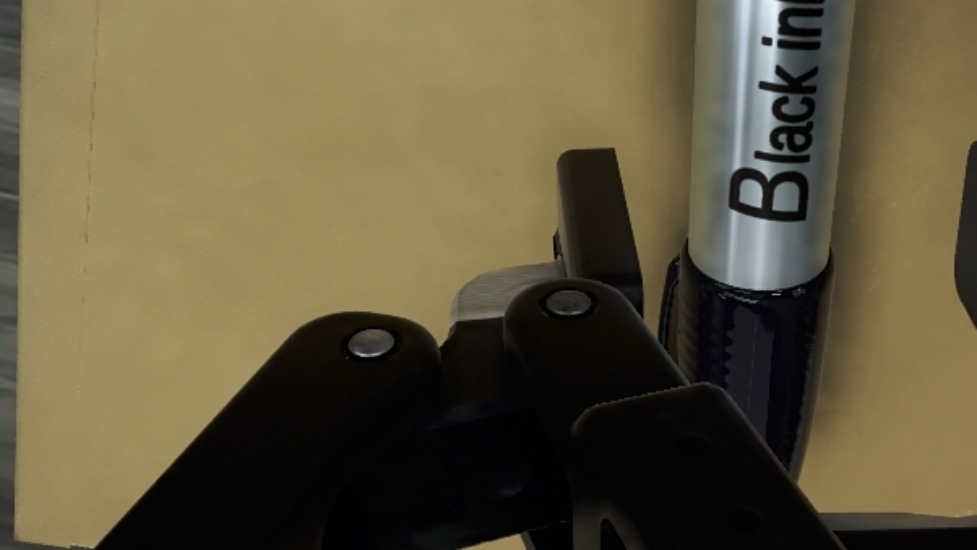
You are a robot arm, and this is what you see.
Operator: my fingertips and the point at x=77, y=260, less than 26cm apart?
Robot: Yes.
Operator: How far must the jaws travel forward to reach the level of the silver cylinder near x=776, y=236?
Robot: 1.1cm ahead.
Operator: How far must I push the gripper forward so the fingertips line up with the point at x=706, y=80?
Robot: Roughly 1.4cm ahead of the tips.
Operator: The point at x=706, y=80 — how much sideways and how much up or down to line up?
Robot: The offset is 0.9cm to the left and 1.2cm up.
